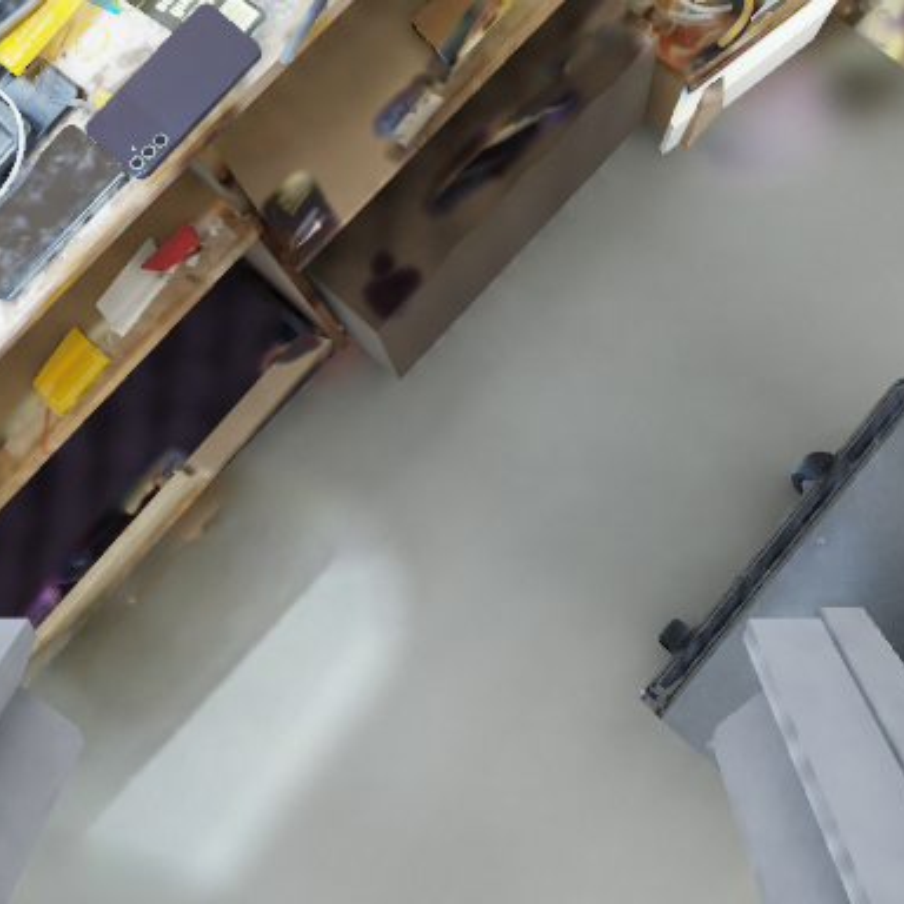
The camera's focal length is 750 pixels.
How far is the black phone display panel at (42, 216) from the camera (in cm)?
67.8
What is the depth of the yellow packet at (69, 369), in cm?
78.0
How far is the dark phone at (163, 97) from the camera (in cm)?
64.7
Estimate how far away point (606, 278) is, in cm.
136.2
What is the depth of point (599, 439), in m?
1.324
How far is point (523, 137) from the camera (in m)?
1.146
